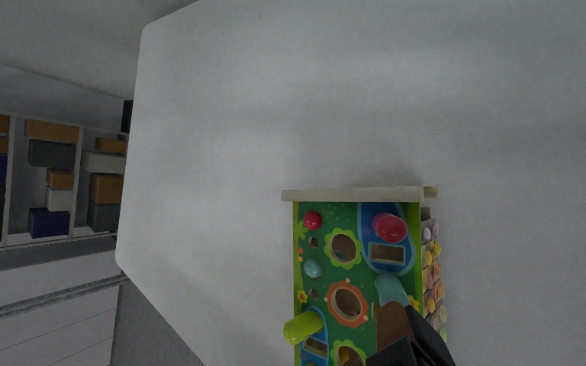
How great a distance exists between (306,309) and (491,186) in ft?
0.734

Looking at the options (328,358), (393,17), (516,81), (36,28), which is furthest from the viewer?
(36,28)

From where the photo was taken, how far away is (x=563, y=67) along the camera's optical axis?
19.3cm

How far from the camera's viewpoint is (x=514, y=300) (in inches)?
8.09

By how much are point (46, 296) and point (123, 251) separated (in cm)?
27.0

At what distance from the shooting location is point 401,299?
0.131 m

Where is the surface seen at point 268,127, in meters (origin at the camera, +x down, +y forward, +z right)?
(-0.100, 0.385, -0.043)

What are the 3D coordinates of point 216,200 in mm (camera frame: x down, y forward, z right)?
(39, 462, -166)

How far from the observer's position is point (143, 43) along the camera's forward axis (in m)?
0.693

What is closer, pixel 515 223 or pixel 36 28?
pixel 515 223

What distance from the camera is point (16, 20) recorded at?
3.159 ft

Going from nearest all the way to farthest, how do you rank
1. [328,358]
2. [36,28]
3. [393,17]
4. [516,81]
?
1. [328,358]
2. [516,81]
3. [393,17]
4. [36,28]

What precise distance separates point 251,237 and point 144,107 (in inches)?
23.13

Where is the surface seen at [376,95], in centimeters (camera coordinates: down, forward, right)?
(-11.6, 28.3, 11.1)

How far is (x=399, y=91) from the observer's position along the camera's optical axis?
0.878 ft

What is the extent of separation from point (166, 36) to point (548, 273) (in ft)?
2.888

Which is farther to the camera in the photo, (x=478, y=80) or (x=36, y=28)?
(x=36, y=28)

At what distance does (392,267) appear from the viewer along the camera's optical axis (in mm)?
162

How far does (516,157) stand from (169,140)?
67.4 cm

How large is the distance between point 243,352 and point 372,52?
549 millimetres

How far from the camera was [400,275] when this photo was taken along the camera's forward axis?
159 mm

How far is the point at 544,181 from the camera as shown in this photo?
0.647 feet

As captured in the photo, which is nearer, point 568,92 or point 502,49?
point 568,92
